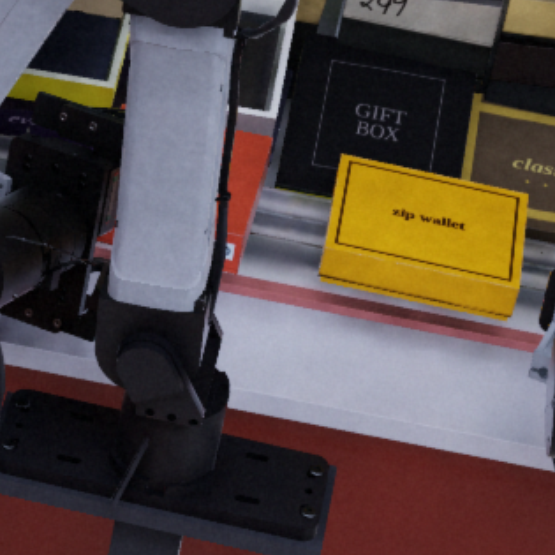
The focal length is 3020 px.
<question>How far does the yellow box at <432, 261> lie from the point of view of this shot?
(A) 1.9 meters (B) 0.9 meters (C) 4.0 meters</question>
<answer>(A)</answer>
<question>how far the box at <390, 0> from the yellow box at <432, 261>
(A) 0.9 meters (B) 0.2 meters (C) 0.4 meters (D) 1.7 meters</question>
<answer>(B)</answer>
